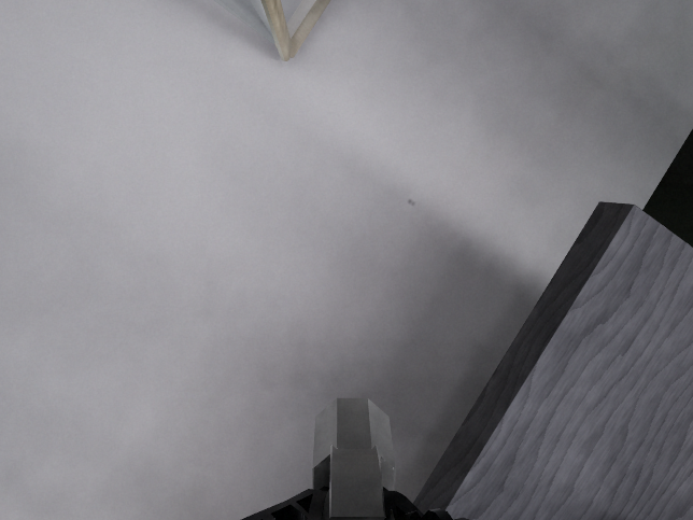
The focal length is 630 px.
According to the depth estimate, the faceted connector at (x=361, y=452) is 11.7 centimeters from the camera.
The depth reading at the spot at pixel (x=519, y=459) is 17.6 centimeters.
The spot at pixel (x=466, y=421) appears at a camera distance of 18.7 centimeters.
